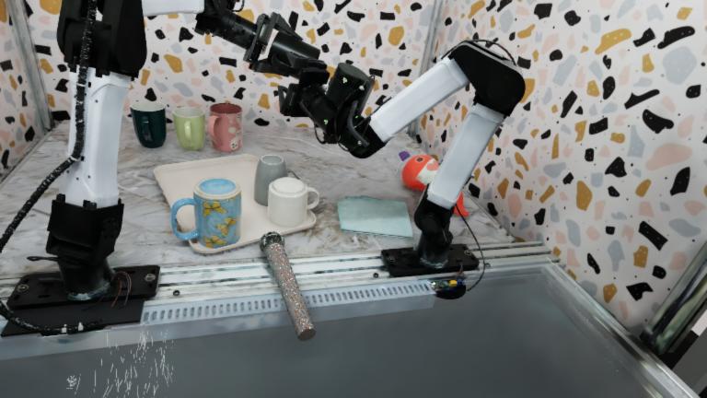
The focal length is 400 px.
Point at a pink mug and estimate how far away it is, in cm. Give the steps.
Position in the image: (226, 126)
Opposite edges: (224, 103), (224, 152)
Size in the image = 152 - 103 = 49 px
Real size ≈ 14.3 cm
Distance = focal length × real size / size in the image = 400 × 14.3 / 49 = 116.7 cm
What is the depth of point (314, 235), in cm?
85.8
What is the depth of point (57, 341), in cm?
57.9
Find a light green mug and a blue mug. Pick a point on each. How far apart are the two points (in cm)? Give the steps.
Light green mug: pixel (190, 133), depth ≈ 105.3 cm
Blue mug: pixel (223, 193), depth ≈ 73.6 cm
Offset across the image ≈ 25.1 cm
Depth offset = 105.3 - 73.6 = 31.7 cm
Straight-line distance = √(offset across the image² + depth offset²) = √(25.1² + 31.7²) = 40.4 cm
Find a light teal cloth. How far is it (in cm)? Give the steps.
Position in the image: (378, 211)
Opposite edges: (337, 212), (409, 219)
Size in the image = √((409 - 337)² + (219 - 212)²) = 72 px
Real size ≈ 16.9 cm
Distance = focal length × real size / size in the image = 400 × 16.9 / 72 = 93.9 cm
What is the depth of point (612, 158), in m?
0.791
